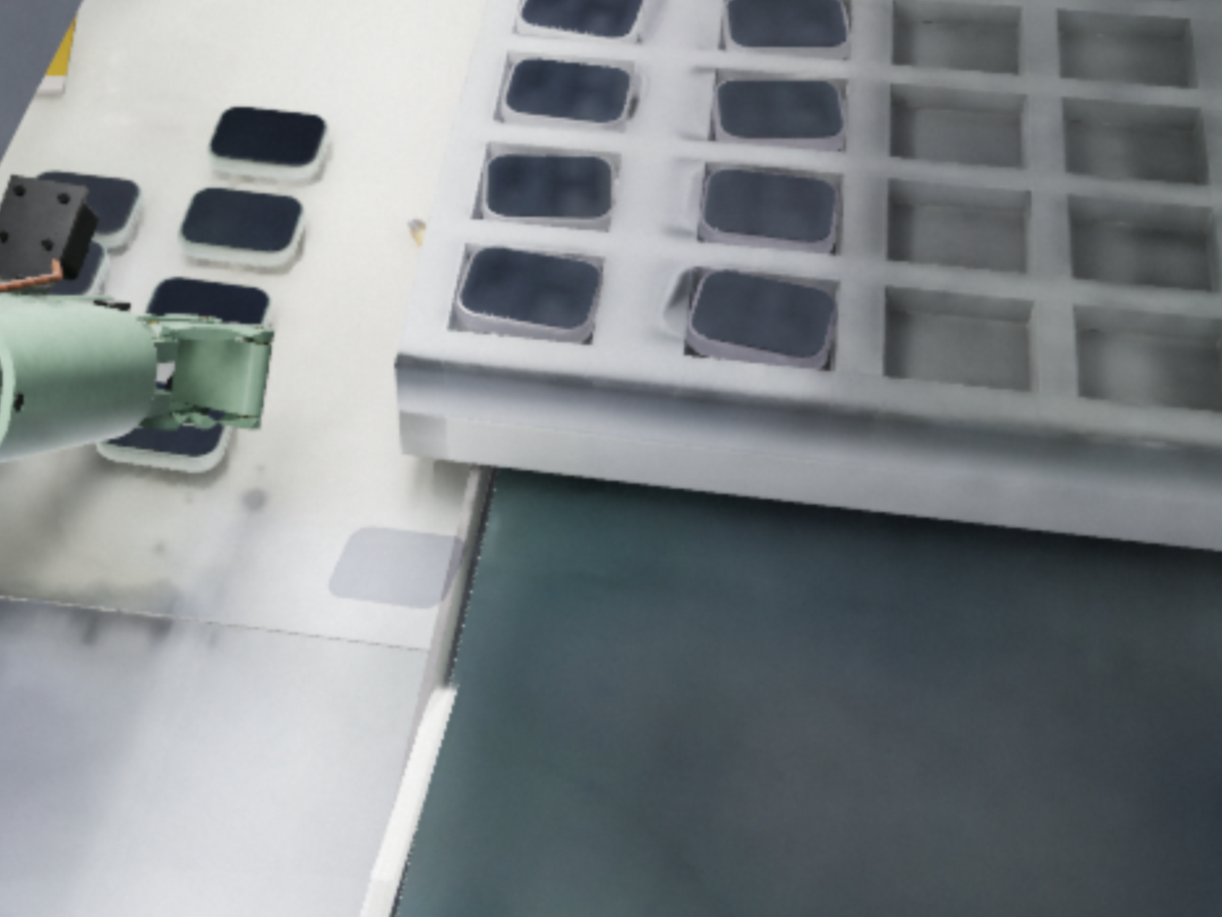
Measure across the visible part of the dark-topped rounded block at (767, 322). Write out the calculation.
Physical span ≈ 4.8 cm
Edges: (690, 308), (832, 335)
Apparent span = sqrt((832 - 690)^2 + (335 - 308)^2) = 145 px
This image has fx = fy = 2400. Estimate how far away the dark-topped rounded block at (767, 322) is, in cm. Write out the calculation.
Distance from the camera = focal length * physical span / apparent span = 2400 * 4.8 / 145 = 79.4 cm
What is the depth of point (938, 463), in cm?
78.9
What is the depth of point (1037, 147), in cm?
87.2
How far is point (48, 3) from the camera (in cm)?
52.8
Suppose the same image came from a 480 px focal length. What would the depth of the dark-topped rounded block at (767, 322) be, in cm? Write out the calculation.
Distance from the camera = focal length * physical span / apparent span = 480 * 4.8 / 145 = 15.9 cm
